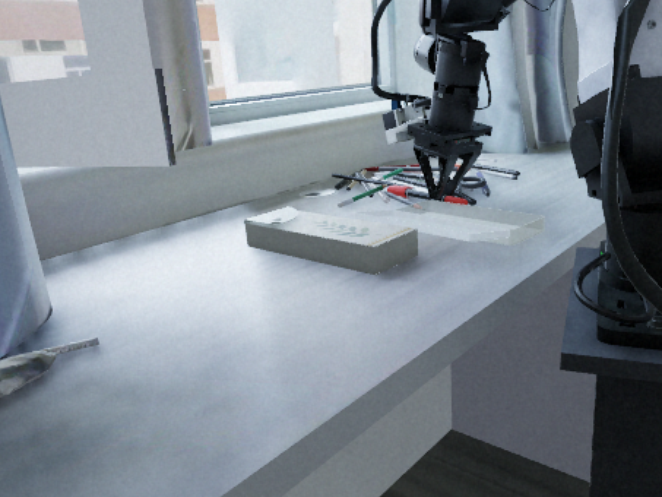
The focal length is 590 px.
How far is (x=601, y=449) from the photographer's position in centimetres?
46.2

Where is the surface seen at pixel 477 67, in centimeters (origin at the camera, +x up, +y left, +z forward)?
(21.9, -17.7, 71.0)

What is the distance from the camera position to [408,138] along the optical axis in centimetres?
82.6

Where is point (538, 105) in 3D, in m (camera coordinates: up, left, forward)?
(0.299, -0.434, 1.224)

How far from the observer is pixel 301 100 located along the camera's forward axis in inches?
47.59

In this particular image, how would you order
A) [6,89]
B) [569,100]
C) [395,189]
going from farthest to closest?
1. [569,100]
2. [395,189]
3. [6,89]

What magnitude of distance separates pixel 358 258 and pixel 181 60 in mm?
237

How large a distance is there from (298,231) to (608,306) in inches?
12.42

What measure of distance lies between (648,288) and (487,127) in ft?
1.540

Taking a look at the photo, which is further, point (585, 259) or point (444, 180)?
point (444, 180)

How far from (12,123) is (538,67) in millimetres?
1021

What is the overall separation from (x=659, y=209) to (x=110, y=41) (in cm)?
40.6

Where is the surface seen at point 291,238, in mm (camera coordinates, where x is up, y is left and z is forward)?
(10, 42, 622)

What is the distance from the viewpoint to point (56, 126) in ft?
1.511

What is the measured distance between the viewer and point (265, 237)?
65.2 centimetres

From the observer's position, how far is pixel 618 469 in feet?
1.512

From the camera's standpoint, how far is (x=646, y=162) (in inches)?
15.89

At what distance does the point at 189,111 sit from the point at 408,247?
251 millimetres

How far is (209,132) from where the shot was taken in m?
0.482

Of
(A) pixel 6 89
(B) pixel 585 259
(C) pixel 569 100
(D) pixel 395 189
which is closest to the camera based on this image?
(A) pixel 6 89

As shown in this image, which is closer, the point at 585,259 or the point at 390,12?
the point at 585,259

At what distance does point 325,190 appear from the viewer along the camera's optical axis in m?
0.948

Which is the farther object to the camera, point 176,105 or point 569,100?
point 569,100
